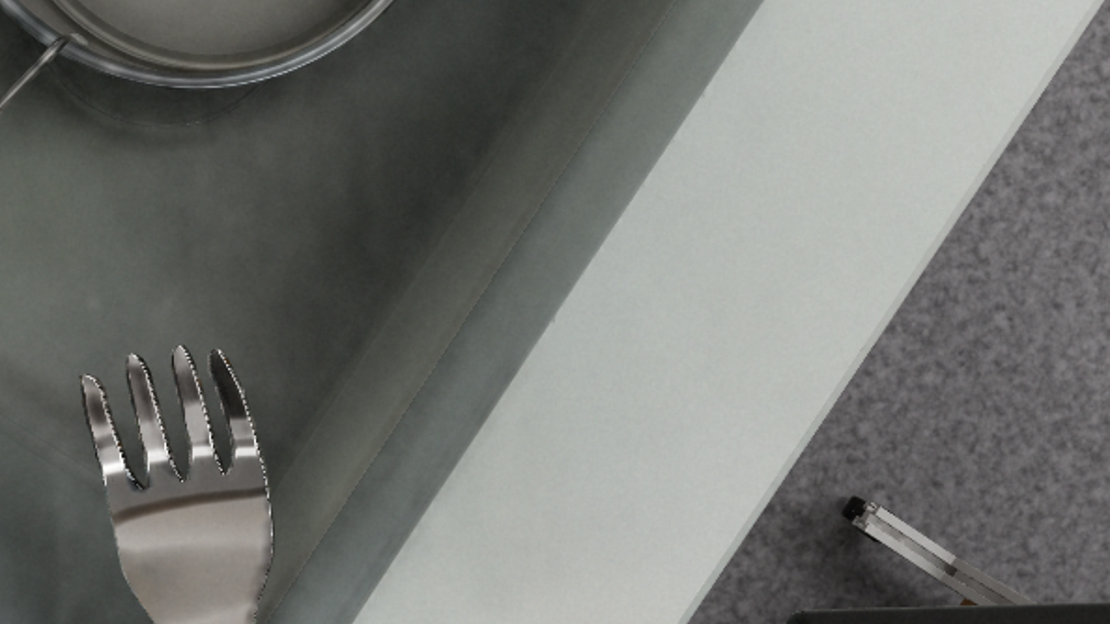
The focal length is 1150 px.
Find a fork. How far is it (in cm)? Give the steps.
Location: (174, 559)
Endpoints: (115, 541), (271, 502)
Span in the image = sqrt((271 - 115)^2 + (541 - 502)^2) = 161 px
Actual span ≈ 2.6 cm
Depth = focal length * actual span / span in the image = 1150 * 2.6 / 161 = 18.6 cm
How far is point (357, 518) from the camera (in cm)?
18.3
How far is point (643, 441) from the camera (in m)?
0.191
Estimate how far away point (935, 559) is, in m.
0.790
